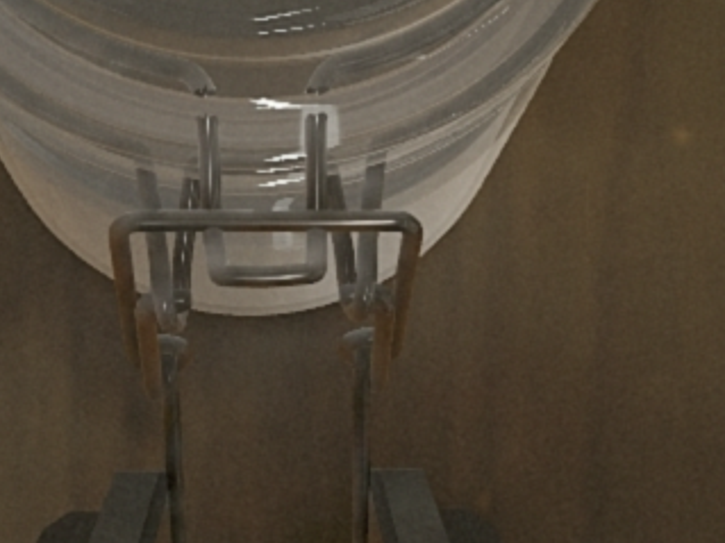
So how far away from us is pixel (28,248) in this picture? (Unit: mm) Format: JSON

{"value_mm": 196}

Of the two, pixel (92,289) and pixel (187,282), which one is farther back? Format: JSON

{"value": "pixel (92,289)"}

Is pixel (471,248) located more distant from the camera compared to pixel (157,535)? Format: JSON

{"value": true}

